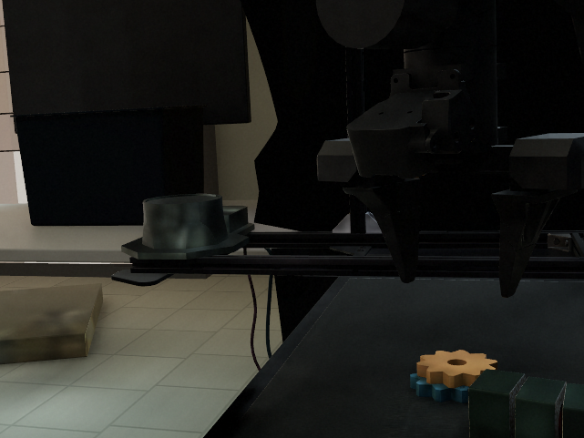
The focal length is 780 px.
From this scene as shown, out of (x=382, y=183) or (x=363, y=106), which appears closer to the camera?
(x=382, y=183)

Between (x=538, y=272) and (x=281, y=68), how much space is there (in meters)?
0.497

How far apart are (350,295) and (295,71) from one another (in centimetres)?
43.5

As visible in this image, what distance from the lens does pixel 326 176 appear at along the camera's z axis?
0.541m

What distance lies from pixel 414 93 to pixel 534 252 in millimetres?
553

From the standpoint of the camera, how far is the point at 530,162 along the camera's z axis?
17.36 inches

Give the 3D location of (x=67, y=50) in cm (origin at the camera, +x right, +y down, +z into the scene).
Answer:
(-55.0, -41.4, 188.0)

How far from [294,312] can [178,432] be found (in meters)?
1.315

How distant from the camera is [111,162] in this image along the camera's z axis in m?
1.561

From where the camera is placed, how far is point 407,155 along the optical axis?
43.7cm

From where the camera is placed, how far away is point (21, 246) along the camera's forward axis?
4.597 ft

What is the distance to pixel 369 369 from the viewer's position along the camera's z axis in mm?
577

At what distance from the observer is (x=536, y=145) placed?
0.443 m

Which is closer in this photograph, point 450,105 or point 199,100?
point 450,105

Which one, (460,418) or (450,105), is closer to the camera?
(450,105)

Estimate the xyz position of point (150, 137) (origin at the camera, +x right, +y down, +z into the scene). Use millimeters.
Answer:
(-280, -163, 1528)

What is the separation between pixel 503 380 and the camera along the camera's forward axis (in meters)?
0.443

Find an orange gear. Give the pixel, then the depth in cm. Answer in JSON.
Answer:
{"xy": [437, 372], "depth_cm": 51.5}
